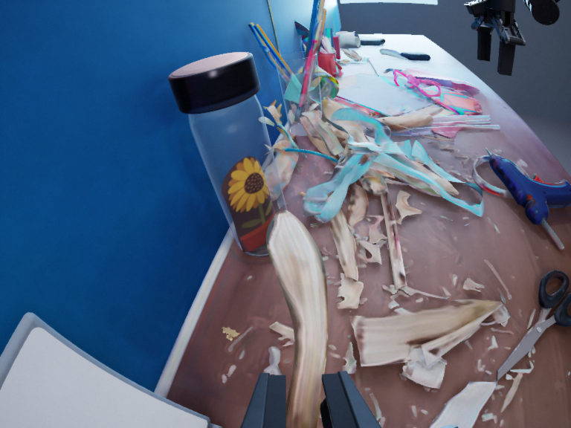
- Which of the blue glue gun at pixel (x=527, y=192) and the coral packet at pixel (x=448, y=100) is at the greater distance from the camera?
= coral packet
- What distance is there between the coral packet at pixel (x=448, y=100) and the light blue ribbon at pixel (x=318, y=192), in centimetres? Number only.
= 42.3
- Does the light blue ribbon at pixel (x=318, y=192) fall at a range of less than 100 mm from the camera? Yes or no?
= no
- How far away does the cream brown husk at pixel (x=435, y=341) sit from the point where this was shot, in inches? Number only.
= 7.2
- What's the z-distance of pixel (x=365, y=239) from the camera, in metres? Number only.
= 0.282
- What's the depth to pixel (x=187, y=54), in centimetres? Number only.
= 24.2
